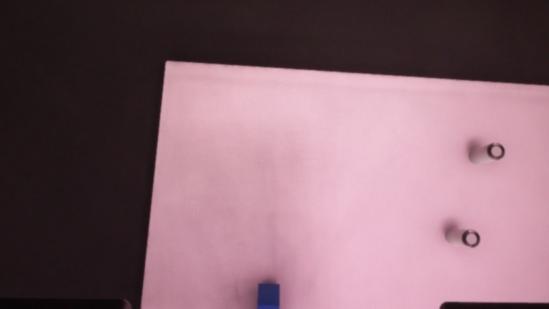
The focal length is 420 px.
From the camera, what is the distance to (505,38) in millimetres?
219

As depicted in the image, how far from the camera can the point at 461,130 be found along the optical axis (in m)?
0.206

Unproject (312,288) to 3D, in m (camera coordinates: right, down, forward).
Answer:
(0.017, 0.062, 0.196)

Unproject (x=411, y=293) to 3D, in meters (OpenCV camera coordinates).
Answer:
(0.063, 0.064, 0.196)

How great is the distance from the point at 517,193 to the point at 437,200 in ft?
0.126

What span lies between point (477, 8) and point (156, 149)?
181mm

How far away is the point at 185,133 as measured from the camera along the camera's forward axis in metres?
0.205

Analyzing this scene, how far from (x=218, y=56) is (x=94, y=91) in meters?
0.065

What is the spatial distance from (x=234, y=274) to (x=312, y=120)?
0.082 metres

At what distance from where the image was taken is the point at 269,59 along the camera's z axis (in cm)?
21.7

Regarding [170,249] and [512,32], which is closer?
[170,249]

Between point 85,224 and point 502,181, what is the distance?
7.95 inches

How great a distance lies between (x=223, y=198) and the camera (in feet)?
0.661

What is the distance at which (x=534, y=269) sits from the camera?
0.198 m

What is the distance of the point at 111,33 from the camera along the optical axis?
218mm

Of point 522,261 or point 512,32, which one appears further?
point 512,32

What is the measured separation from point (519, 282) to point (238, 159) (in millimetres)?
143

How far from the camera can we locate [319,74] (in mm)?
209

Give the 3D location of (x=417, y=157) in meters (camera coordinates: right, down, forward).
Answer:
(0.069, 0.002, 0.204)

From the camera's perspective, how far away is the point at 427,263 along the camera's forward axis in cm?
19.8
